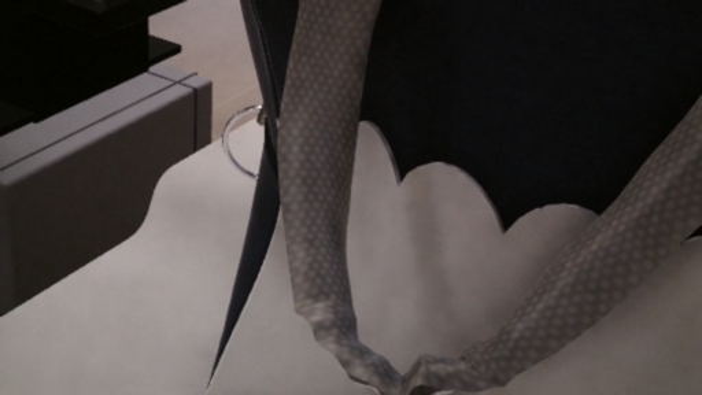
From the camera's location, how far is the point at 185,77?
1.813 m

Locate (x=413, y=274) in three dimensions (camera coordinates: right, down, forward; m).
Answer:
(0.014, 0.018, 0.290)

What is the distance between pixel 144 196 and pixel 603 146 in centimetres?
154.4

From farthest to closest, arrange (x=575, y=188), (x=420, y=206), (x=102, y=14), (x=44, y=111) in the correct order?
(x=44, y=111) > (x=102, y=14) > (x=420, y=206) > (x=575, y=188)

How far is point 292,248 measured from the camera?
0.868 ft

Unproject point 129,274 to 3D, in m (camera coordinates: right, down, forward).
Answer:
(-0.082, 0.029, 0.468)

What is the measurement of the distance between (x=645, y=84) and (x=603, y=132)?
1.3 centimetres

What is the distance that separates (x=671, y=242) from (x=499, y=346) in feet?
0.121

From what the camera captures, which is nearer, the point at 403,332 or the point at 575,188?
the point at 575,188

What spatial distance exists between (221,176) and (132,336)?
12.1cm

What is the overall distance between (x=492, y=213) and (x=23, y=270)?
4.583 ft

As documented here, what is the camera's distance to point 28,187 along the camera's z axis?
154.8 cm

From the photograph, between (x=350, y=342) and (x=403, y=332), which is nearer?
(x=350, y=342)

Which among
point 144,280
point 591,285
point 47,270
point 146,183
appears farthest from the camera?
point 146,183

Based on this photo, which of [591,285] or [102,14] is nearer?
[591,285]

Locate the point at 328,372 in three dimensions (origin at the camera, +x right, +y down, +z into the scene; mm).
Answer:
(-6, 45, 325)

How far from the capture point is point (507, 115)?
0.265m

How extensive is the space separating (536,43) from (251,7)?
99 mm

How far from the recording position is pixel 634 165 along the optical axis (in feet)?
0.826

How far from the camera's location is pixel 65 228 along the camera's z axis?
163.4cm

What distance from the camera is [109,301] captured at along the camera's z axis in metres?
0.452

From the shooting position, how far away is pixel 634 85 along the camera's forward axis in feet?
0.815

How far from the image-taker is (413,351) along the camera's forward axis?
295mm
